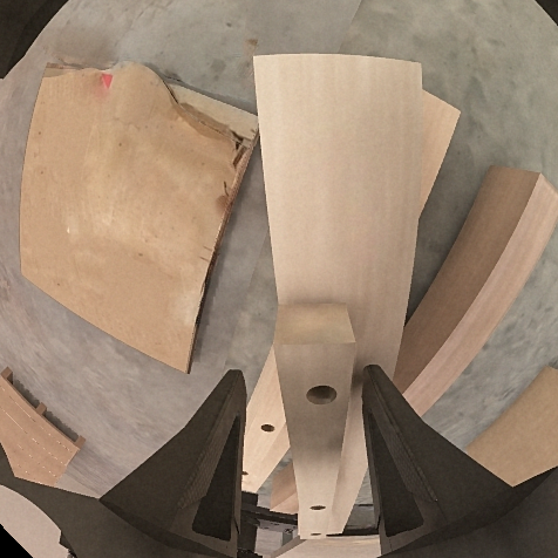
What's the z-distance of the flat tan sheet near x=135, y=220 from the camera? 35 inches
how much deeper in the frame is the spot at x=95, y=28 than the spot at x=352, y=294 22 inches
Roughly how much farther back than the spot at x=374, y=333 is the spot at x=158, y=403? 53 inches
